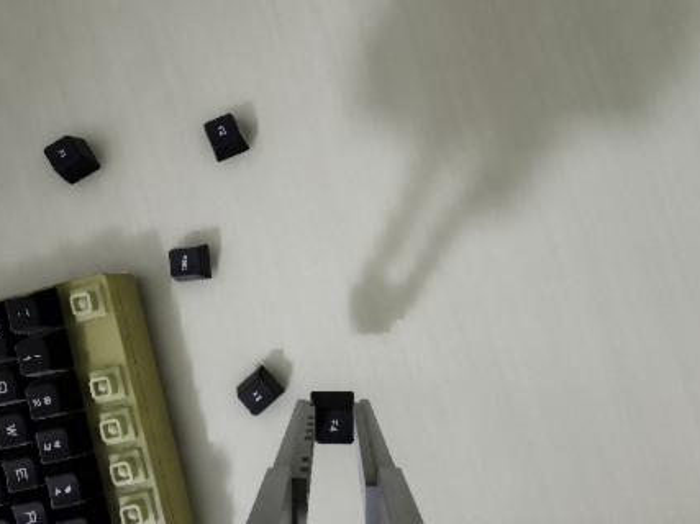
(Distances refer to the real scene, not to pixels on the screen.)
### Between the point at column 271, row 218 and the point at column 533, row 174, how far is it? Reply in plain English.
About 5.5 inches apart.

### For this image, determine the depth of the point at column 104, row 382. Reply in plain English.
4.7 inches or so.

### Estimate the distance between the camera and the black esc keycap at column 186, row 259. Reply in plain English.
Maybe 5.3 inches.

### Quick one: depth of the point at column 153, row 374? Reply in plain English.
The camera is 5.4 inches from the point at column 153, row 374.

### Is the point at column 605, row 493 less than 3 inches out from the lens?
No.

### Along the viewing direction, how far away is the point at column 405, row 436? Reply in plain English.
It's roughly 5.9 inches from the lens.

### From the camera, how far is the point at column 533, row 174? Reply in plain English.
Somewhere near 6.2 inches.

